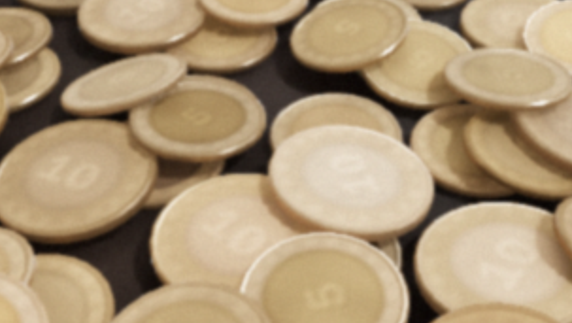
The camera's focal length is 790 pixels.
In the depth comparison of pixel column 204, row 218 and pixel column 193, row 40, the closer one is pixel column 204, row 218.
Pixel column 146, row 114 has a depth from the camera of 14.1 centimeters.
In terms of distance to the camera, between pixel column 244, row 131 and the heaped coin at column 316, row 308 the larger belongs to pixel column 244, row 131.
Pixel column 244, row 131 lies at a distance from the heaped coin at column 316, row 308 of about 4.0 centimeters.
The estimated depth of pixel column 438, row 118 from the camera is 14.5 centimeters.
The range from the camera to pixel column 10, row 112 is 15.1 centimeters.
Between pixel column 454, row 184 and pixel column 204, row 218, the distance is 4.2 centimeters.
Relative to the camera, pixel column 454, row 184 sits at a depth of 13.2 centimeters.
